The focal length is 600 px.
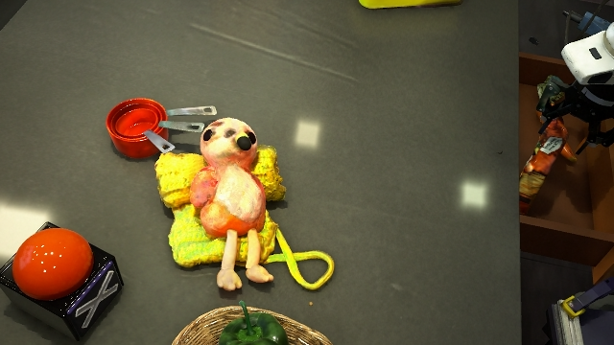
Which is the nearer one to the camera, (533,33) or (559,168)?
(559,168)

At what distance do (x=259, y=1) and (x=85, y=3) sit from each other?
13.33 inches

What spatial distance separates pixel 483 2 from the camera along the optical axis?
125.0cm

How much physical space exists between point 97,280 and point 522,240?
683 millimetres

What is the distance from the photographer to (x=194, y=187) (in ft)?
2.661

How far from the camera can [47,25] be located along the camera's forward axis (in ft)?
3.674

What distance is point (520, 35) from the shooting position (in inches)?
104.84

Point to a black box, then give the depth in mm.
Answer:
[38,286], 686 mm

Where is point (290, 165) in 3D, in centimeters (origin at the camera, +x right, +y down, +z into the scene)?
(-2.7, -1.1, 94.6)

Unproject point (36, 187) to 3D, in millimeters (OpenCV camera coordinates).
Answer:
(-402, 22, 890)

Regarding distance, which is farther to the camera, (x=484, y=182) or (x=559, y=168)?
(x=559, y=168)

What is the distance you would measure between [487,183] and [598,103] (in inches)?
7.77

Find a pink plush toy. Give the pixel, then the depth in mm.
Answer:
[214, 193], 812 mm

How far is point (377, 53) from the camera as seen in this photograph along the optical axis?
1.128 metres

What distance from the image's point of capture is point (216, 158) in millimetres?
815

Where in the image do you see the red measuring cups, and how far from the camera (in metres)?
(147,147), 0.914 metres

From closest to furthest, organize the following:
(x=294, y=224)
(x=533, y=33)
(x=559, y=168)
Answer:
1. (x=294, y=224)
2. (x=559, y=168)
3. (x=533, y=33)

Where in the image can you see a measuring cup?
[146, 126]

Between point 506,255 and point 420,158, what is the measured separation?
20.6cm

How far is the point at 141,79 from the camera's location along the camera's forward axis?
104.6 centimetres

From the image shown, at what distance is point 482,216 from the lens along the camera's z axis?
907mm
